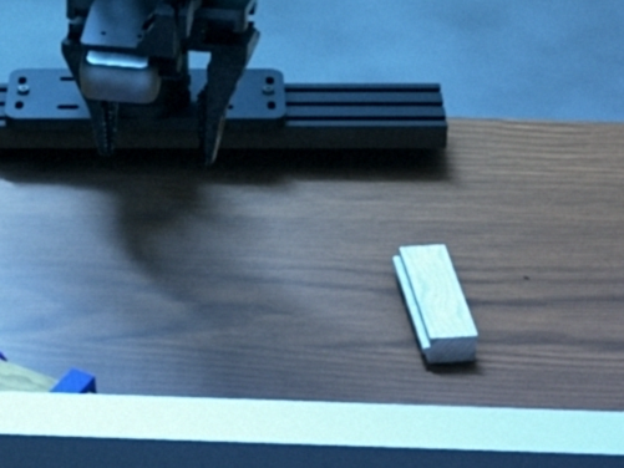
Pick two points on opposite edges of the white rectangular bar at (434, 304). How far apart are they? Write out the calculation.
Real size ≈ 3.6 cm
Opposite edges: (409, 313), (463, 295)
Size in pixels = √((463 − 409)² + (313 − 295)²) = 57 px
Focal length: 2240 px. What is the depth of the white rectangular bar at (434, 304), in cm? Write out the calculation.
Depth = focal length × real size ÷ size in pixels = 2240 × 3.6 ÷ 57 = 141.5 cm
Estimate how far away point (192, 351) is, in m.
1.421
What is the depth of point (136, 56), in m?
1.201
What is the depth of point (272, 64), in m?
3.215
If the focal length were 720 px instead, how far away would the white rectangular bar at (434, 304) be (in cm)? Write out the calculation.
Depth = focal length × real size ÷ size in pixels = 720 × 3.6 ÷ 57 = 45.5 cm
